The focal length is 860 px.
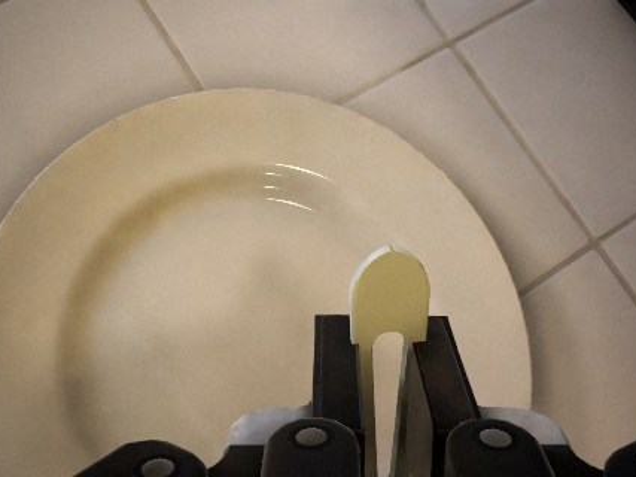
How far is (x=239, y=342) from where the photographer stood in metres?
0.334

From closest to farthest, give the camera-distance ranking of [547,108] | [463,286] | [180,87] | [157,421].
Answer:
1. [157,421]
2. [463,286]
3. [180,87]
4. [547,108]

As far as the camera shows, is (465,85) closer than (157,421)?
No

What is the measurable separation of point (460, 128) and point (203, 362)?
6.10 inches

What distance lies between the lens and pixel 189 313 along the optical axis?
33.4 cm

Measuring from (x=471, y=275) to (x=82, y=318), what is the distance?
15.1cm

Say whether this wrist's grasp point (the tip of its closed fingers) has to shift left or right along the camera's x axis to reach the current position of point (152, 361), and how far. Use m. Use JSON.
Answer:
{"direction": "left", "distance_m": 0.074}

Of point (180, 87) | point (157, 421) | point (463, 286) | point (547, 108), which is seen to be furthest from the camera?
point (547, 108)

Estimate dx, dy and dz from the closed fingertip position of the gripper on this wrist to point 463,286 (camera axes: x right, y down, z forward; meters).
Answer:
(0.047, -0.004, 0.189)

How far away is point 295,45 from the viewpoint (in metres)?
0.384

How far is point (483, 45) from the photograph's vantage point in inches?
15.76

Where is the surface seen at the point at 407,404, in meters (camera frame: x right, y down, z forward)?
(0.015, 0.028, 0.145)

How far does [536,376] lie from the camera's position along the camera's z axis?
0.358m

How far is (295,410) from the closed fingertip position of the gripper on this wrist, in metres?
0.033

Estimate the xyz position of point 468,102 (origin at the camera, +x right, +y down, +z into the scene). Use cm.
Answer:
(6.8, -6.2, 39.0)

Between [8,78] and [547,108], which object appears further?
[547,108]

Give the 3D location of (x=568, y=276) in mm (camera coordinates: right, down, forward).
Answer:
(108, 16, 373)

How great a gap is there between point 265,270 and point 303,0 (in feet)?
0.427

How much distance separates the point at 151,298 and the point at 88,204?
0.043 meters

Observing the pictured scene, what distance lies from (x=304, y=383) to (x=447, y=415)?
0.218 metres

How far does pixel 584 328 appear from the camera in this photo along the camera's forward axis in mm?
368

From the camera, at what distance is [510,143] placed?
0.388 m

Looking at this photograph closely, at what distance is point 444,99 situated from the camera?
1.276ft

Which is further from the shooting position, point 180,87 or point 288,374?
point 180,87

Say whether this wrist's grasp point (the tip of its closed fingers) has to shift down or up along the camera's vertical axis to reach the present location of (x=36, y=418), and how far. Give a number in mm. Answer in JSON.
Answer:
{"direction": "down", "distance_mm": 40}

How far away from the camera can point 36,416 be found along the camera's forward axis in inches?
11.98

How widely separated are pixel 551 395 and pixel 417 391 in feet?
0.793
